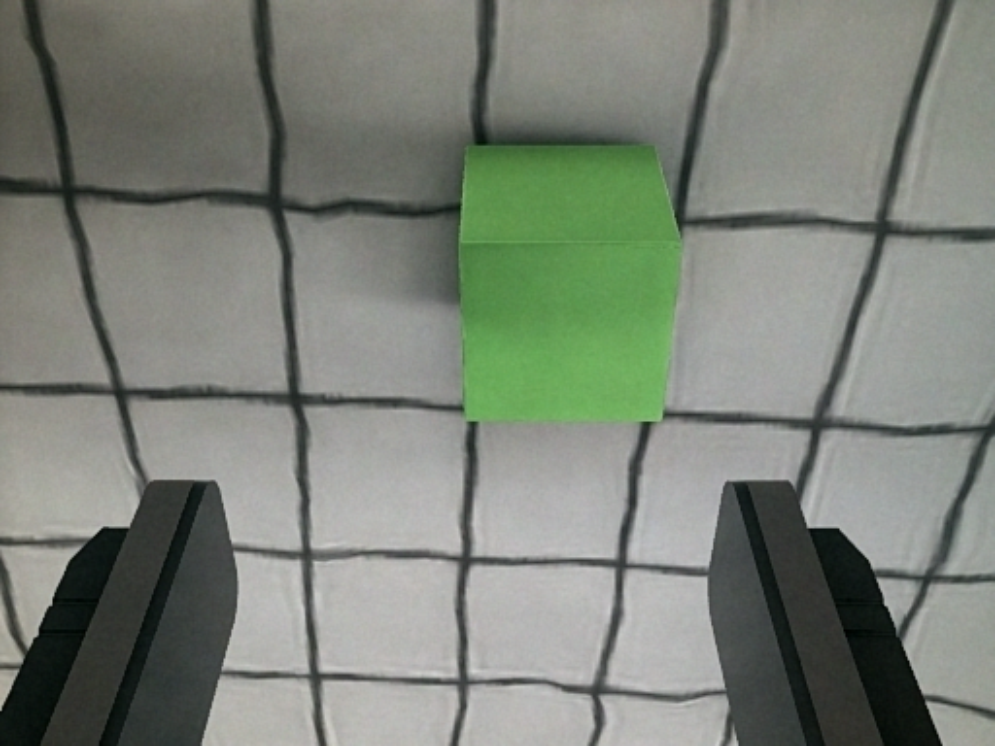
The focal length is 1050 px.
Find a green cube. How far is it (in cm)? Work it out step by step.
Pixel: (558, 333)
Edges: (570, 146), (570, 421)
Apparent span = 421 − 146 = 275 px
Actual span ≈ 4.9 cm
Distance from the camera = focal length × actual span ÷ apparent span = 1050 × 4.9 ÷ 275 = 18.7 cm
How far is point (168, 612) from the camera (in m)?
0.104
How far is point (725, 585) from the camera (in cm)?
12.1
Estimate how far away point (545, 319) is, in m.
0.171
